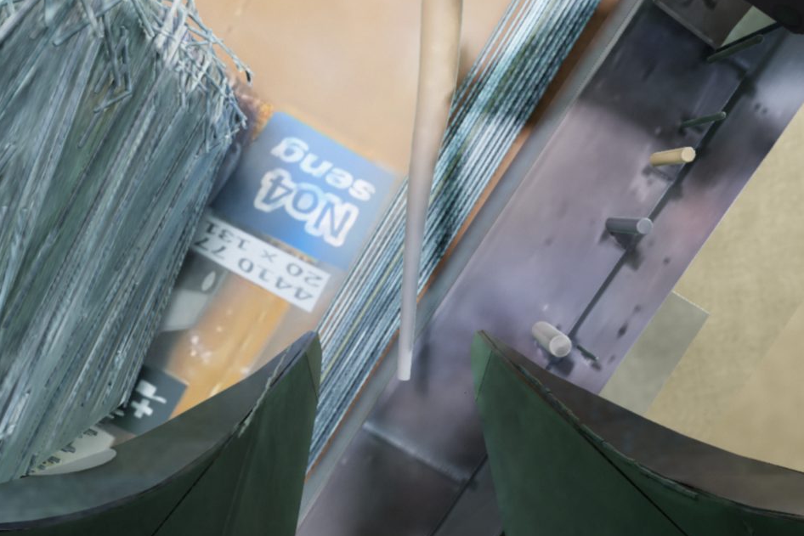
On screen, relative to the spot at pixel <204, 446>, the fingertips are higher.
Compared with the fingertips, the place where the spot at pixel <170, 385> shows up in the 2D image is lower.
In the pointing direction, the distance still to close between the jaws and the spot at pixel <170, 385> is 7.9 cm.
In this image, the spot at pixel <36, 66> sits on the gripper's left.
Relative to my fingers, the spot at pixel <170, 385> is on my left.
